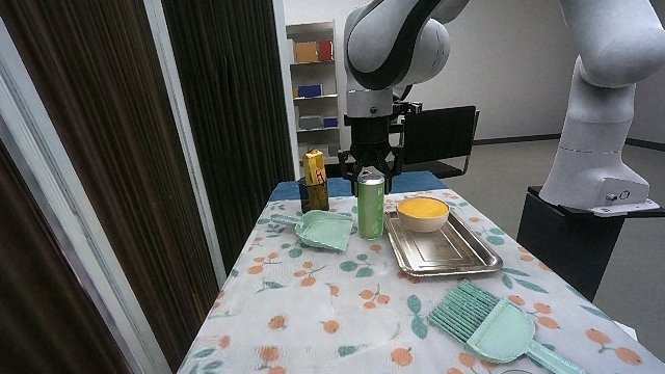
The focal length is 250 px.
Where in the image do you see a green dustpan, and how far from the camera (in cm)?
(328,230), 62.5 cm

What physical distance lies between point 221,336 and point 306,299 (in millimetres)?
133

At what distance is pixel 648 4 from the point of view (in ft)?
1.56

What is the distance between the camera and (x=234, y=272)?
50.7cm

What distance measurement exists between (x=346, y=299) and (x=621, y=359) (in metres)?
0.34

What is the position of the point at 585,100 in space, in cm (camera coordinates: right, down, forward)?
(59.1, -20.3, 59.6)

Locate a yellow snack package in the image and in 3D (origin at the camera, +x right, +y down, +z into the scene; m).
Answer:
[312,166], at (-0.053, -0.053, 0.671)

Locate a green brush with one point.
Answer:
[493,336]

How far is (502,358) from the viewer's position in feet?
1.01

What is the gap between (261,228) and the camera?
2.181 feet

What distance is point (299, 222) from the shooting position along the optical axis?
2.064 feet

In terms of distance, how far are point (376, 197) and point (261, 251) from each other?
28.1 centimetres

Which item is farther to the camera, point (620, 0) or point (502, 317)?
point (620, 0)

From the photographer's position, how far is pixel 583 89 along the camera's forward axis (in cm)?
60.0

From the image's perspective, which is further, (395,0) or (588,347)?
(588,347)

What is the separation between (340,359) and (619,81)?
2.293 feet

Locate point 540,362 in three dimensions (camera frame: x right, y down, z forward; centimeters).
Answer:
(25.0, 21.0, 30.6)

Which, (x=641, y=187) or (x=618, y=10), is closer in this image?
(x=618, y=10)

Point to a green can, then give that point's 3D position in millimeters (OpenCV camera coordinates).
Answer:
(365,184), at (68, -5, 528)

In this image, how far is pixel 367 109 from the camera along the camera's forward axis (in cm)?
45.4

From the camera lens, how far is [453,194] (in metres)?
0.77
